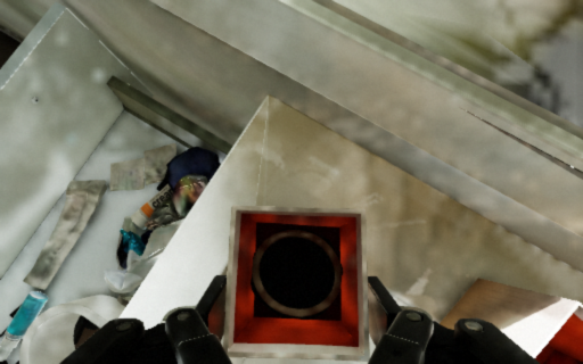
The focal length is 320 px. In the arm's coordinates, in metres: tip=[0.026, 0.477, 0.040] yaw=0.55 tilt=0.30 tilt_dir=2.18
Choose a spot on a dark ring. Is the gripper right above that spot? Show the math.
Dark ring: at (330, 300)
Going straight down, the gripper lands at: (296, 280)
Offset right in the image ≈ 0.020 m
Offset up in the image ≈ -0.010 m
Image right, in the arm's axes = (cos(yaw), sin(yaw)) = (cos(0.55), sin(0.55)) = (0.853, 0.523)
Image up, in the arm's axes = (-sin(yaw), cos(yaw)) = (-0.523, 0.853)
Move = offset right × image right + offset up × image up = 0.020 × (0.853, 0.523) + (-0.010) × (-0.523, 0.853) = (0.022, 0.002) m
New position = tip + move = (0.026, 0.477) + (0.022, 0.002) = (0.048, 0.479) m
Length of the move = √(0.022² + 0.002²) = 0.022 m
Lined up (within 0.02 m)? 0.022 ≥ 0.02, so no
